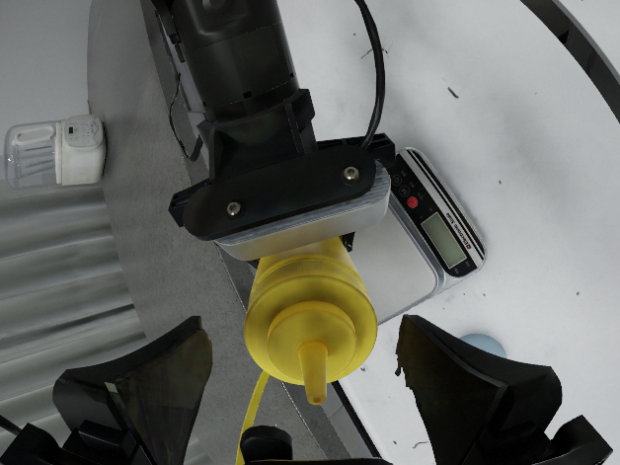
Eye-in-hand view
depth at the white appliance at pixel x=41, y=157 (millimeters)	601
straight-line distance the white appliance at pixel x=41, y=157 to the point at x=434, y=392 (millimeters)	1011
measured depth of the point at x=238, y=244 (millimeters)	112
